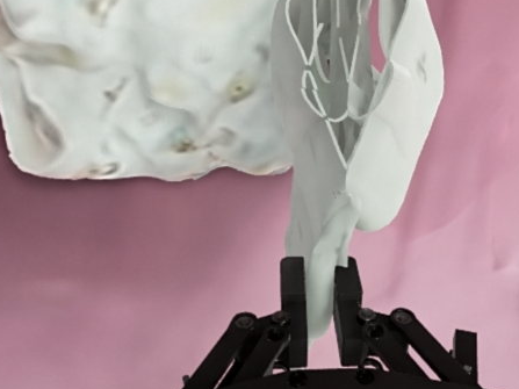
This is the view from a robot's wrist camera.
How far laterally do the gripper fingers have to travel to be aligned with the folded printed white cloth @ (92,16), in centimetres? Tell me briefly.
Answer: Something like 11.2 cm left.
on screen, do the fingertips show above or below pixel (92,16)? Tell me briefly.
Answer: The fingertips appear below pixel (92,16) in the image.
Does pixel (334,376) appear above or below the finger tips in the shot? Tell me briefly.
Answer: In the shot, pixel (334,376) is below the finger tips.
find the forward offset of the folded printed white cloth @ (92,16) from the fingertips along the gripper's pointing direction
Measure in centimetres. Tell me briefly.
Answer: 16.3 cm.
